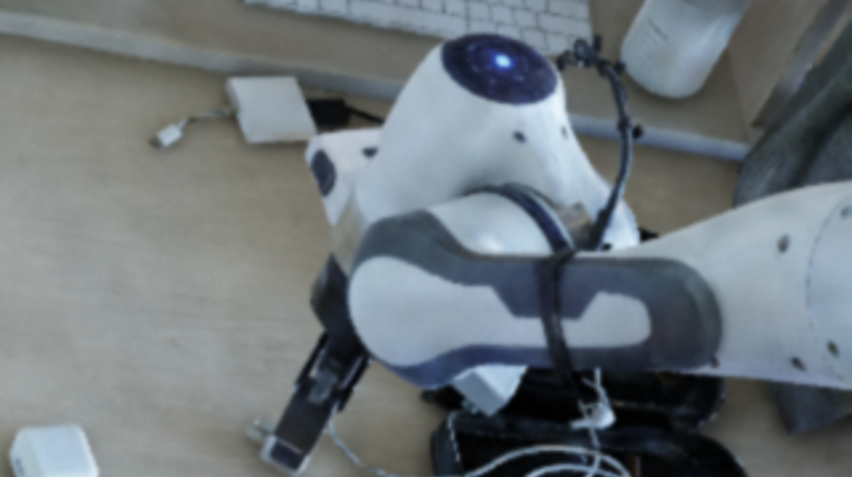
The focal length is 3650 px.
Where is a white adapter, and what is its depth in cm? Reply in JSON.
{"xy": [272, 107], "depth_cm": 259.3}
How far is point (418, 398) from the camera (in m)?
2.455
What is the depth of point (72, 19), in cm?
258.7
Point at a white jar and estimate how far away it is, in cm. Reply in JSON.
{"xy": [675, 6], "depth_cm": 264.7}
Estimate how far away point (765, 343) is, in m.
1.908
